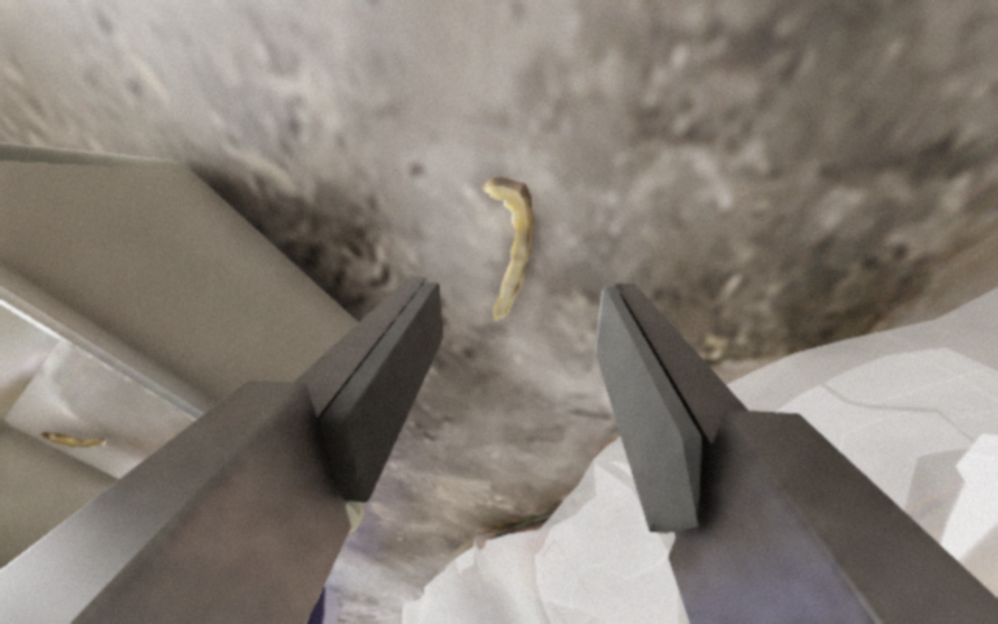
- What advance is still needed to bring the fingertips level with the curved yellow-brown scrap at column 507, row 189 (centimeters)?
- Approx. 4.7 centimetres.
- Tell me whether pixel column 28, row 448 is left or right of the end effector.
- Left.
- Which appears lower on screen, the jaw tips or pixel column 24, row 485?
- Pixel column 24, row 485.
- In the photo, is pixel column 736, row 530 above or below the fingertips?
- Below.
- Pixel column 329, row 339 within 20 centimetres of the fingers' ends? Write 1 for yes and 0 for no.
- 1
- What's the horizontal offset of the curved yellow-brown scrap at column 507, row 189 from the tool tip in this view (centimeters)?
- 0.6 centimetres left.
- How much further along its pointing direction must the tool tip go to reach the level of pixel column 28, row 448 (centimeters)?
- Approx. 6.0 centimetres.
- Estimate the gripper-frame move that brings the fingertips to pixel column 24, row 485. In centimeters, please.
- 30.6 centimetres left, then 15.7 centimetres down, then 4.6 centimetres forward.
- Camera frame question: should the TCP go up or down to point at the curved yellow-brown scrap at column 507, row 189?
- Up.
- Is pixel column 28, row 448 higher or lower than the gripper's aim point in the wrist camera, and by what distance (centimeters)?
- 14.1 centimetres down.
